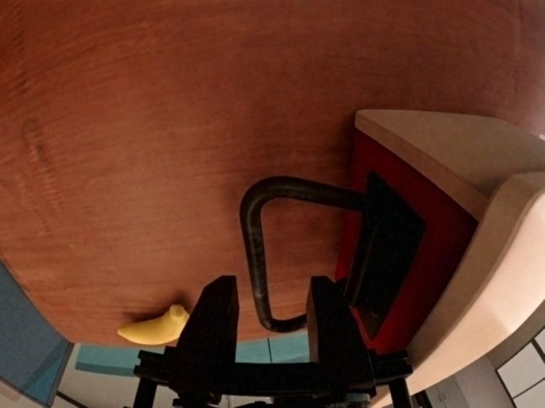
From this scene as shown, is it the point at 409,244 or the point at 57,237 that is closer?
the point at 409,244

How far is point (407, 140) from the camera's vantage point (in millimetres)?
78

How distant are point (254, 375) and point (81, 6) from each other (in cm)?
17.4

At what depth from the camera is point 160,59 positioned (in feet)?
0.310

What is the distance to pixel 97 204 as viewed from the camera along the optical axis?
127mm

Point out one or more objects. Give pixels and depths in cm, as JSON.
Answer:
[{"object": "yellow toy banana", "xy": [151, 329], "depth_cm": 17.1}, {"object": "wooden box", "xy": [503, 236], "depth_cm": 3.8}]

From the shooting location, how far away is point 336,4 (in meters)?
0.091

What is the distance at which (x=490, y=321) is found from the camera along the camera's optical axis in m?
0.064

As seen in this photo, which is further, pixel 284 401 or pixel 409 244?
pixel 409 244

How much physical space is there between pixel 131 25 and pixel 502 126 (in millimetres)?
211

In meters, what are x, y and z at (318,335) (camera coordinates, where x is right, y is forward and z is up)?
(0.015, 0.078, -0.045)

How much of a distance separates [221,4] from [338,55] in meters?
0.059

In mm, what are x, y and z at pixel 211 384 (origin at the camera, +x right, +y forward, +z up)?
(-19, 65, -57)

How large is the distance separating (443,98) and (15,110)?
0.253m

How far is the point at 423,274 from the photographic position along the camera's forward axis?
0.263 feet

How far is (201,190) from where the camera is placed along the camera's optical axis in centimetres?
13.3

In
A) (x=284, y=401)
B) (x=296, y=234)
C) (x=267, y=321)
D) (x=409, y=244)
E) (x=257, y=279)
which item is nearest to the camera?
(x=284, y=401)

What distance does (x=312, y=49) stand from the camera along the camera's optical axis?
0.102 meters
